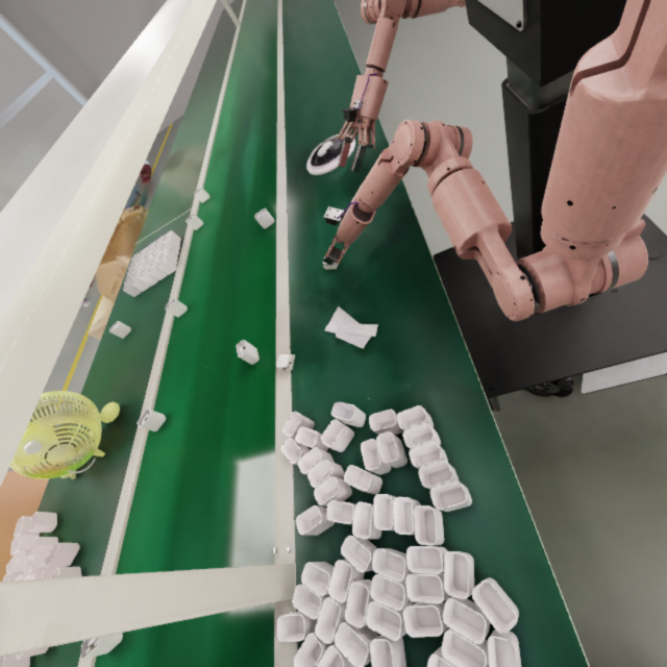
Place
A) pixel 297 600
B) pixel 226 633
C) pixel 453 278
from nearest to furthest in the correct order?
pixel 297 600, pixel 226 633, pixel 453 278

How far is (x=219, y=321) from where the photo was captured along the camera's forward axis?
95.2 centimetres

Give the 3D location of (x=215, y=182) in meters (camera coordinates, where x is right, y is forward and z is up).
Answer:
(-0.519, 1.468, 0.660)

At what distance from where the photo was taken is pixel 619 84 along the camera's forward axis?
193 mm

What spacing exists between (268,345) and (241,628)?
519 mm

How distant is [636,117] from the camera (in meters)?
0.193

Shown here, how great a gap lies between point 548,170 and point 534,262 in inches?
14.79

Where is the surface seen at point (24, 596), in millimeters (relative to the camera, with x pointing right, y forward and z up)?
(-231, 250, -196)

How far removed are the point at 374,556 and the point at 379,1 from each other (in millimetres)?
1055

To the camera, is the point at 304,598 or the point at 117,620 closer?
the point at 117,620

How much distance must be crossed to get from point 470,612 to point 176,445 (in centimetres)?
66.6

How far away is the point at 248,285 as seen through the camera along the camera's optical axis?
0.970 metres

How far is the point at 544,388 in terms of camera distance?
1.055m

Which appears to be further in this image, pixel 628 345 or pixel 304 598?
pixel 628 345

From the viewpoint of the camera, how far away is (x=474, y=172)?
0.418m

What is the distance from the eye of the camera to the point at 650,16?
0.172m

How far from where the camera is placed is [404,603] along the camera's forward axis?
0.402 meters
